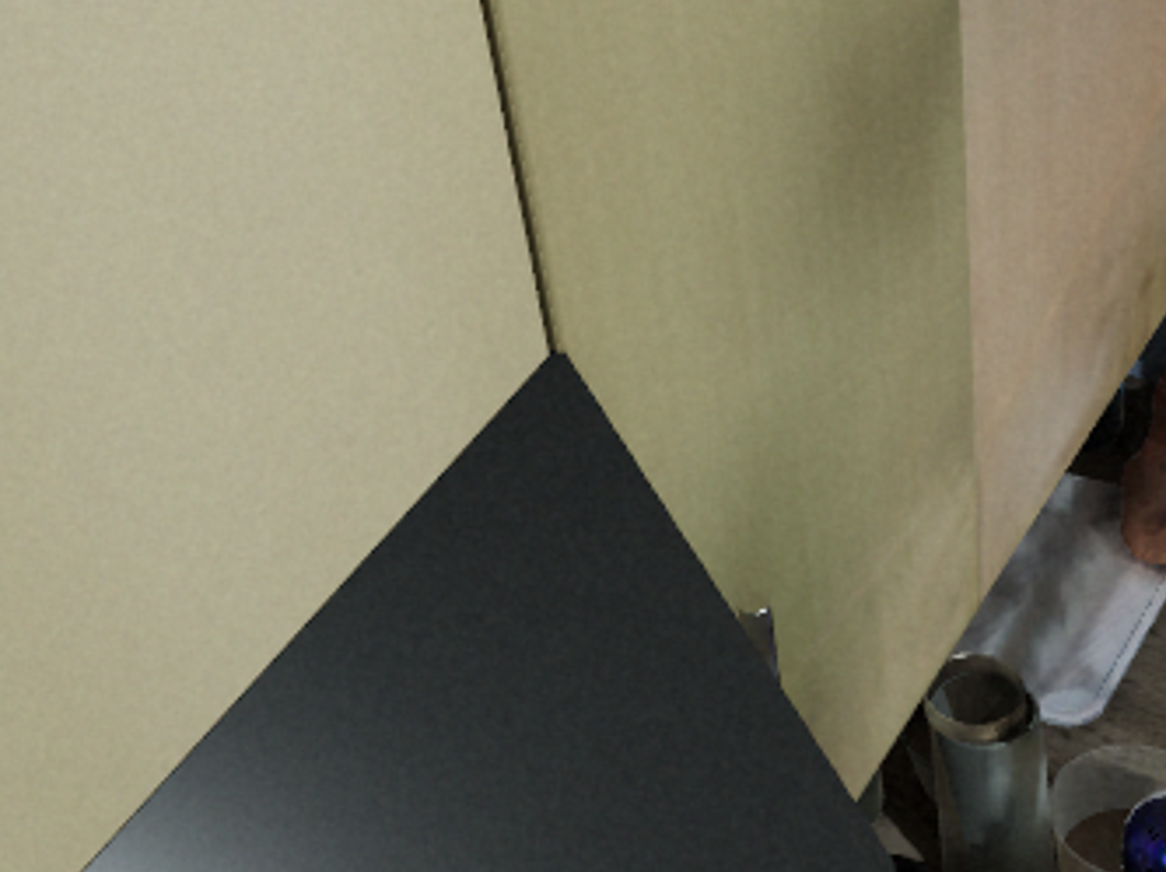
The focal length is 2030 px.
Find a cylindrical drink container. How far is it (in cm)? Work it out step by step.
Pixel: (992, 751)
Opposite edges: (934, 792), (1046, 779)
Span in pixels = √((1046 - 934)² + (792 - 779)²) = 113 px
Real span ≈ 7.9 cm
Distance = focal length × real span / span in pixels = 2030 × 7.9 / 113 = 141.9 cm
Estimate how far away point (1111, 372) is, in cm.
111.6
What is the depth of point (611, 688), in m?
0.593
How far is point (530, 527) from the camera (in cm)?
60.7
